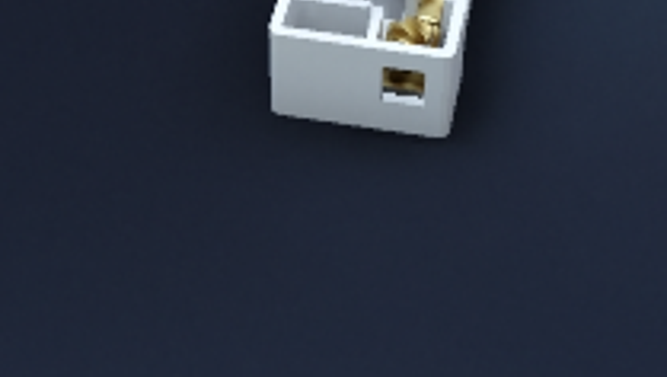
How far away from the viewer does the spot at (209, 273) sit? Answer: It's 186 mm away.
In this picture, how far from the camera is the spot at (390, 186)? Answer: I'd say 194 mm.
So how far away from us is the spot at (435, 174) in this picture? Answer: Estimated at 196 mm.
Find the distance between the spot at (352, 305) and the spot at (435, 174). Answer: That's roughly 20 mm.
